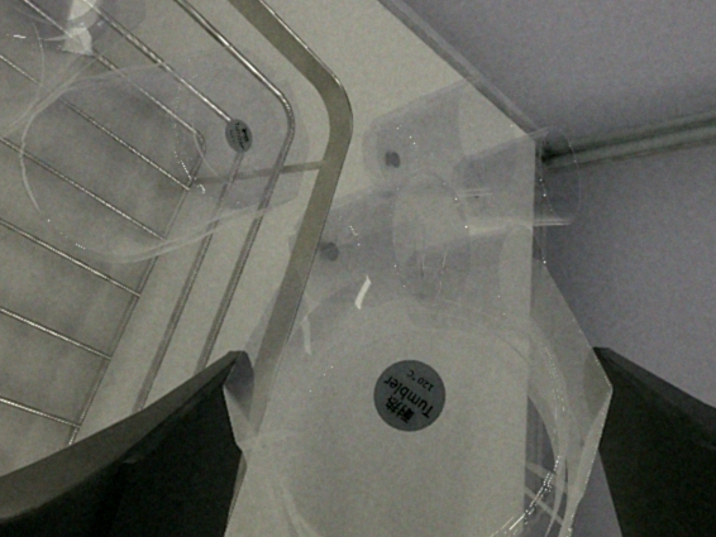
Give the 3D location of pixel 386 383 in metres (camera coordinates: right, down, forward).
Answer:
(0.005, 0.021, 0.116)

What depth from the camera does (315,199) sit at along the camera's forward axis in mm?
281

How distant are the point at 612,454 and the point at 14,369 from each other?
0.832ft

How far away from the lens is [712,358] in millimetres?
628

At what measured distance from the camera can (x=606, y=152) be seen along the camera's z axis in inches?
28.69

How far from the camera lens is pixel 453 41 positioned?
0.605 meters

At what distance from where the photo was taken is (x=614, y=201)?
73.8 cm

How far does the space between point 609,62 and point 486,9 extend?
5.76 inches

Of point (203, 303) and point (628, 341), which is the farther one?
point (628, 341)

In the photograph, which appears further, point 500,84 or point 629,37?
point 500,84

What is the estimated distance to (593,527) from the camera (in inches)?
26.25

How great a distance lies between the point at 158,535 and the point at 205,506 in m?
0.021

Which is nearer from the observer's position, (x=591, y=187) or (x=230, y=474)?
(x=230, y=474)

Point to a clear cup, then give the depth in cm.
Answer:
[378,483], 10.9 cm

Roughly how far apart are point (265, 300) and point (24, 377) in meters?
0.138

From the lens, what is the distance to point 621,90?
2.141 feet

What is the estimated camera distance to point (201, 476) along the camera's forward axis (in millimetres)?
116

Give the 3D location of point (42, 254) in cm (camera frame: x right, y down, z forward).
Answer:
(-14.0, -0.7, 29.8)
